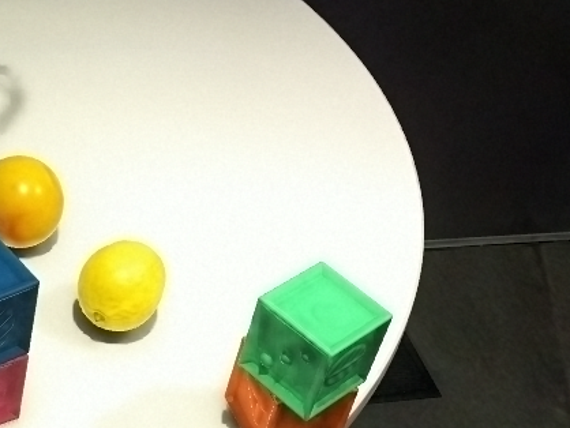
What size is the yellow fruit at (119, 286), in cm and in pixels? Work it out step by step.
Actual size ≈ 5.9 cm
Edge pixels: (88, 318), (155, 251)
Size in pixels = √((155 - 88)² + (318 - 251)²) = 95 px
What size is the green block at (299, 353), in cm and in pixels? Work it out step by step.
Actual size ≈ 7.5 cm
Edge pixels: (270, 392), (353, 284)
Size in pixels = √((353 - 270)² + (392 - 284)²) = 136 px
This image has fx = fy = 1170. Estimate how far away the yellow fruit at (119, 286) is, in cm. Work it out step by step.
Distance from the camera = focal length · actual size / size in pixels = 1170 · 5.9 / 95 = 72.7 cm
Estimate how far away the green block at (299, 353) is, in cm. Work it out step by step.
Distance from the camera = focal length · actual size / size in pixels = 1170 · 7.5 / 136 = 64.5 cm
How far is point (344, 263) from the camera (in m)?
0.839
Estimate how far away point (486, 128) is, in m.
1.984
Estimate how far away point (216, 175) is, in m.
0.890
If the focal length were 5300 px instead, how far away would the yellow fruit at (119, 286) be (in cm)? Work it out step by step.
Distance from the camera = focal length · actual size / size in pixels = 5300 · 5.9 / 95 = 329.2 cm
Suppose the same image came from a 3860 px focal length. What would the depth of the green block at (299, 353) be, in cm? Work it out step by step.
Distance from the camera = focal length · actual size / size in pixels = 3860 · 7.5 / 136 = 212.9 cm
